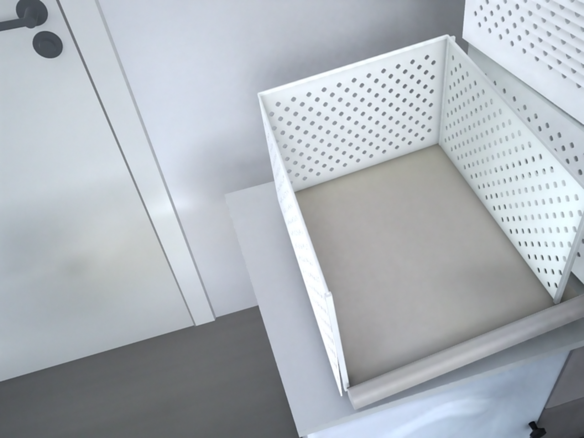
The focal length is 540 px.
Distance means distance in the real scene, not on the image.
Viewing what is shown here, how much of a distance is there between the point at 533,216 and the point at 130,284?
1.06 m

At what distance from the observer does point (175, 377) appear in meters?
1.56

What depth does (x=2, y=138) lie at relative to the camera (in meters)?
1.12

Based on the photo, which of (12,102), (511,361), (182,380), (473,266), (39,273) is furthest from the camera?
(182,380)

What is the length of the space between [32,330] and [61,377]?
0.19 m

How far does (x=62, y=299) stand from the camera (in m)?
1.46

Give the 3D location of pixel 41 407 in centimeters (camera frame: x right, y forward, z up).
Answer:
(-71.6, 154.8, -53.8)

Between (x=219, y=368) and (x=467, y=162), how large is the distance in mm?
990

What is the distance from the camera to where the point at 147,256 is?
1440 mm

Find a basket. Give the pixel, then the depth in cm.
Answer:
[433,309], 74.4 cm

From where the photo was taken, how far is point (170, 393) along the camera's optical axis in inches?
60.24

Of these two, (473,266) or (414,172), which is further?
(414,172)

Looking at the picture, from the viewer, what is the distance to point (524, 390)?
2.692ft

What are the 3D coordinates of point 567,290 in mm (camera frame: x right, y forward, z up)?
(374, 735, -97)

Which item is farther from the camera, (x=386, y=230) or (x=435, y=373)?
(x=386, y=230)

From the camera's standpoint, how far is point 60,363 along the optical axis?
5.369 feet

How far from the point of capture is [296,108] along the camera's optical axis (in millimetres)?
845

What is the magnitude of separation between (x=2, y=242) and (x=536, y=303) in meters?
1.17
